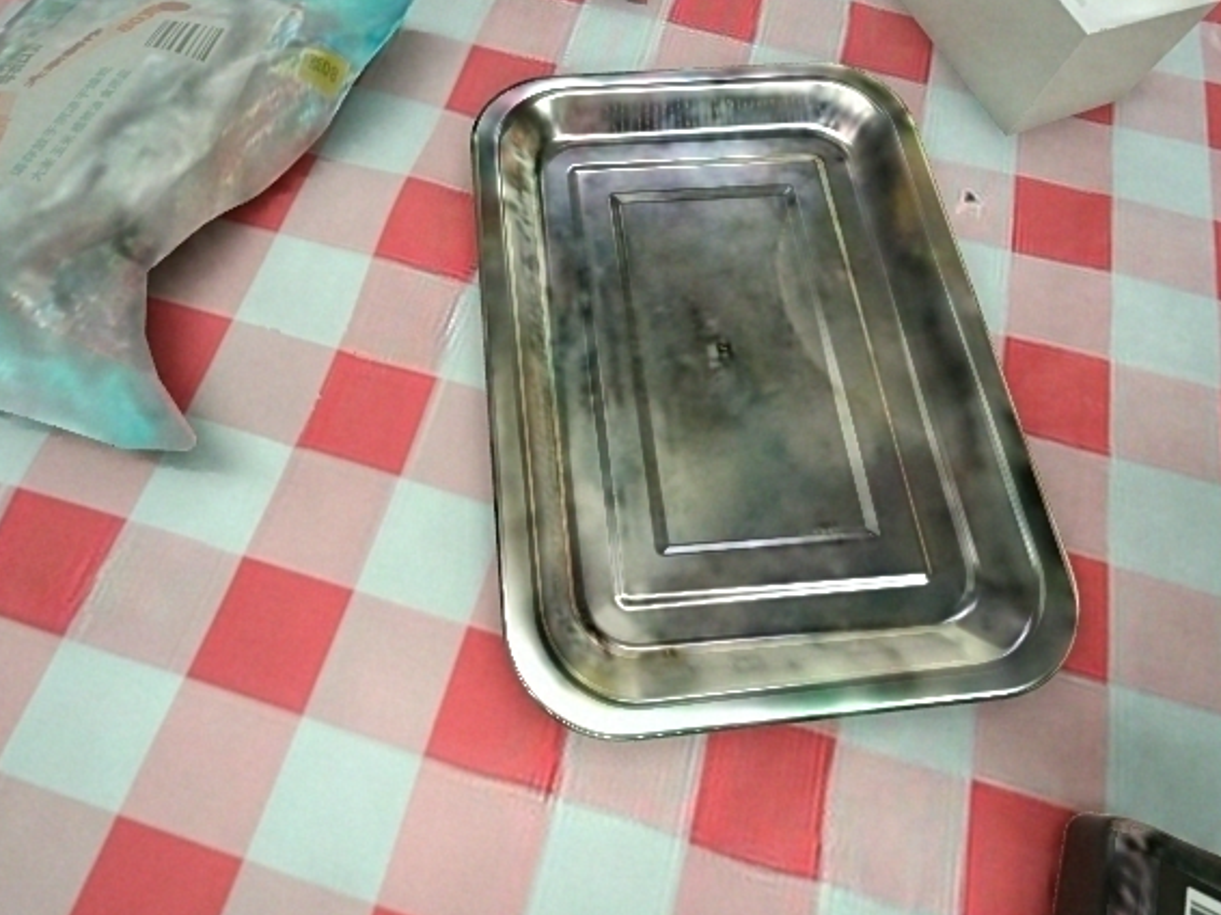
Question: Is the breadth of the silver metal tray smaller than 4 inches? (yes/no)
Answer: No

Question: What is the depth value of the silver metal tray? [inches] Digits only.
Answer: 10.4

